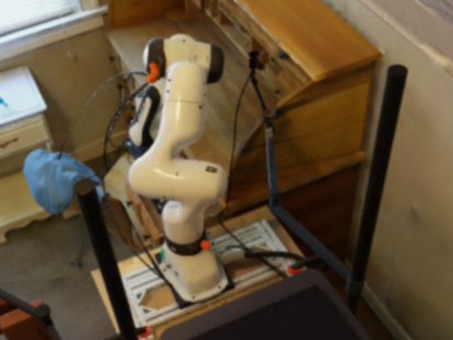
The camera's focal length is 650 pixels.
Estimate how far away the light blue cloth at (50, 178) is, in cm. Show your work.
Actual span ~ 22.2 cm
Opposite edges: (31, 192), (79, 160)
Span in pixels = sqrt((79 - 31)**2 + (192 - 160)**2) = 58 px
Depth = focal length * actual span / span in pixels = 650 * 22.2 / 58 = 248.8 cm
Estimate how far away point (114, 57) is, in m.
3.01
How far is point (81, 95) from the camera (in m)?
3.25
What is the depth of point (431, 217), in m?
2.12
